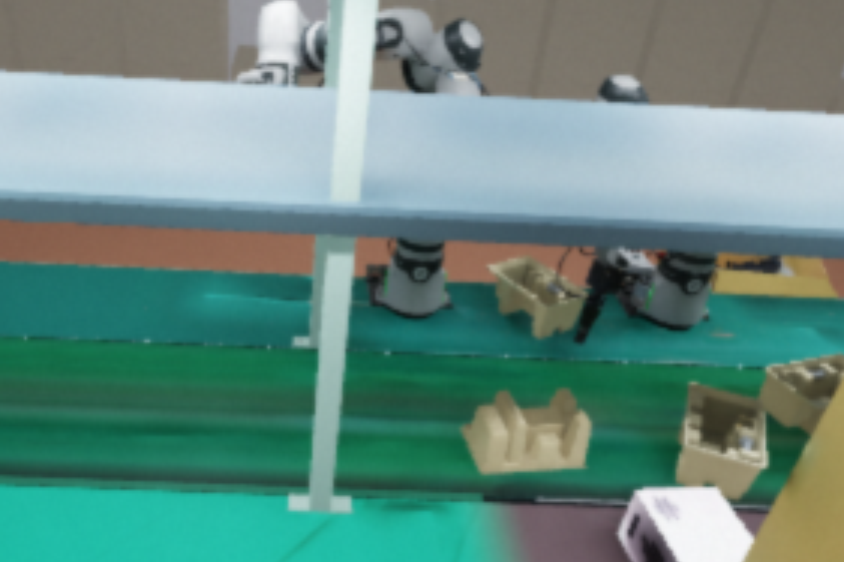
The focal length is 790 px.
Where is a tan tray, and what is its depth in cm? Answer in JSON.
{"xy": [713, 428], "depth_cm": 164.0}
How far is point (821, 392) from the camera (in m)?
1.722
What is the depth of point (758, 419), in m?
1.546
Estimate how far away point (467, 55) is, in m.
1.814
